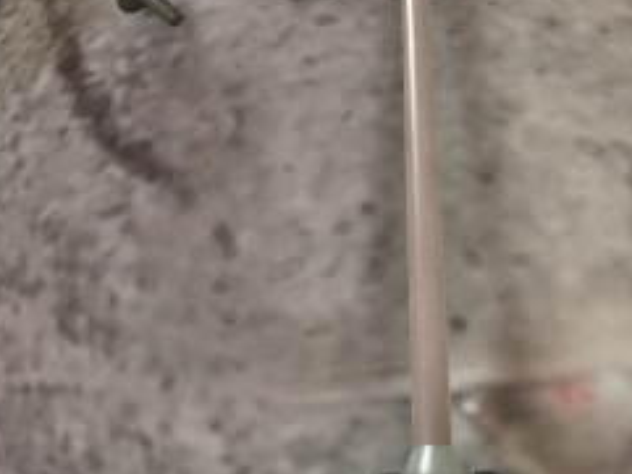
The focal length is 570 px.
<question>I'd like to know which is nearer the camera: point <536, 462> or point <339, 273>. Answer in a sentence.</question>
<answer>Point <536, 462> is nearer.</answer>
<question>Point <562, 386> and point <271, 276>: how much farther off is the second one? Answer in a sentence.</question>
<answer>It's 1.1 in deeper.</answer>
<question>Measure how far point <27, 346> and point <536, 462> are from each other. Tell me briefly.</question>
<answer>About 5.4 in apart.</answer>
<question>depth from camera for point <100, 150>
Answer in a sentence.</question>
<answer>Its depth is about 6.6 in.</answer>
